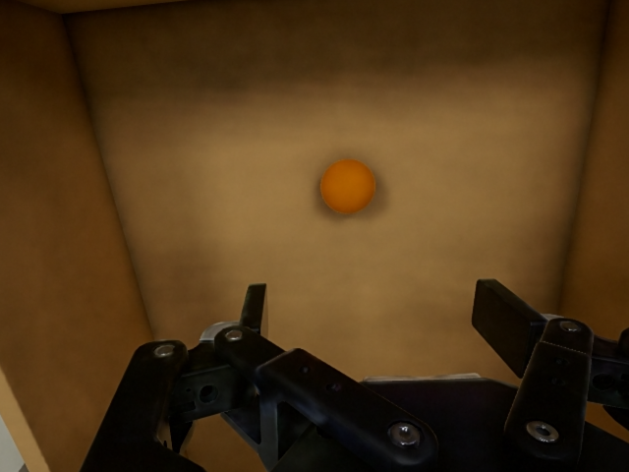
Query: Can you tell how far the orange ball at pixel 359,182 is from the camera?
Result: 0.265 metres.
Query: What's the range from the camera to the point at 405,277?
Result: 0.336 metres.
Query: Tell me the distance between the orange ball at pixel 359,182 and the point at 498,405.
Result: 0.194 metres.
